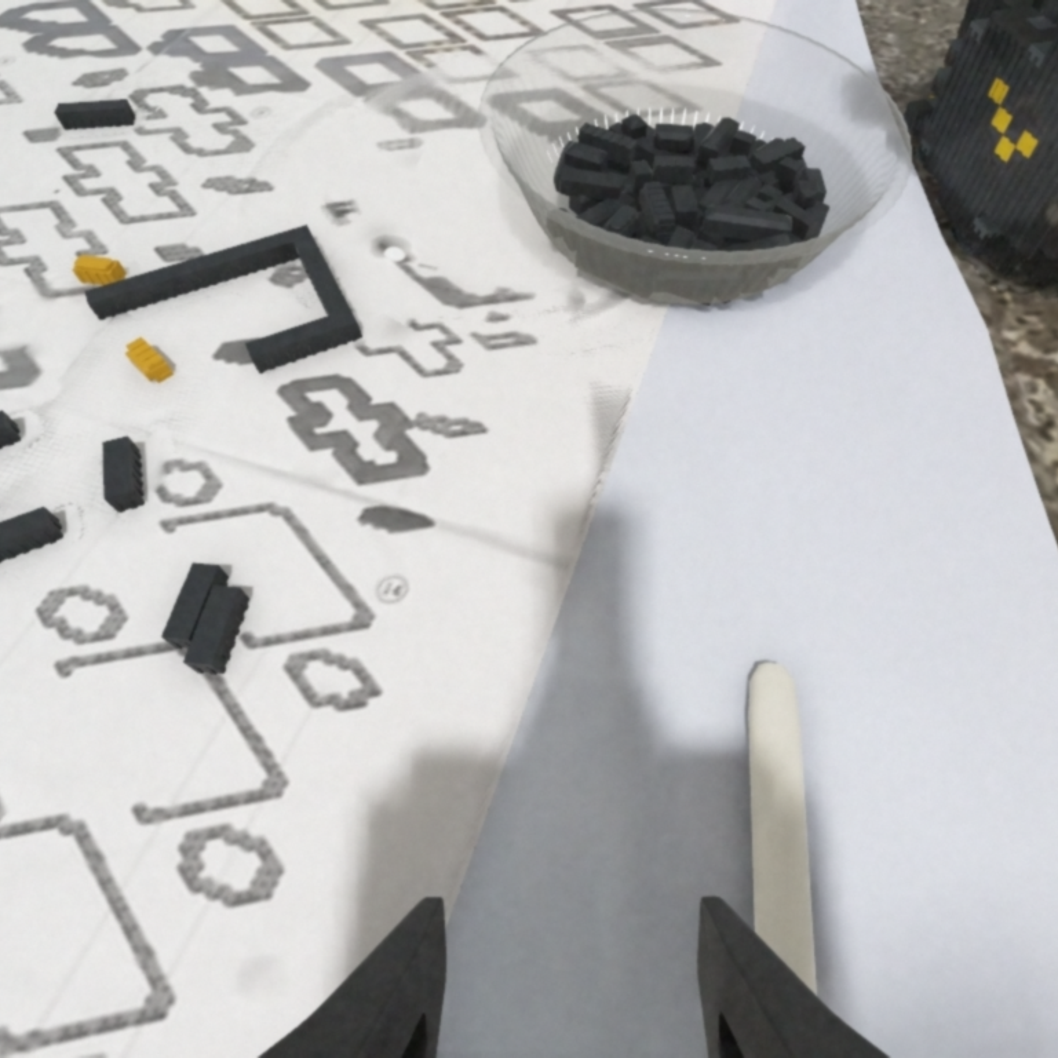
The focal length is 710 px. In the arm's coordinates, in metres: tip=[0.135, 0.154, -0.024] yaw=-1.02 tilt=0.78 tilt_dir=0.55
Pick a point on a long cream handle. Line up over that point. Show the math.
Long cream handle: at (787, 868)
Going straight down, the gripper lands at: (570, 937)
Error right in the image ~ 0.047 m
Error up in the image ~ 0.012 m
Image right, in the arm's axes = (cos(yaw), sin(yaw)) = (cos(-1.02), sin(-1.02)) = (0.523, -0.852)
Image up, in the arm's axes = (-sin(yaw), cos(yaw)) = (0.852, 0.523)
Move = error right * image right + error up * image up = 0.047 * (0.523, -0.852) + 0.012 * (0.852, 0.523) = (0.035, -0.034) m
Target = tip + move = (0.135, 0.154) + (0.035, -0.034) = (0.170, 0.120) m
Distance to move = sqrt(0.035**2 + (-0.034)**2) = 0.049 m
Lined up to begin with (within 0.02 m)? 0.049 >= 0.02, so no
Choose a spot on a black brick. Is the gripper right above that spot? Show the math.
Black brick: at (590, 186)
Going straight down, the gripper lands at: (570, 937)
Error right in the image ~ 0.007 m
Error up in the image ~ 0.235 m
Image right, in the arm's axes = (cos(yaw), sin(yaw)) = (cos(-1.02), sin(-1.02)) = (0.523, -0.852)
Image up, in the arm's axes = (-sin(yaw), cos(yaw)) = (0.852, 0.523)
Move = error right * image right + error up * image up = 0.007 * (0.523, -0.852) + 0.235 * (0.852, 0.523) = (0.204, 0.117) m
Target = tip + move = (0.135, 0.154) + (0.204, 0.117) = (0.339, 0.271) m
Distance to move = sqrt(0.204**2 + 0.117**2) = 0.235 m
Lined up (within 0.02 m)? 0.235 >= 0.02, so no
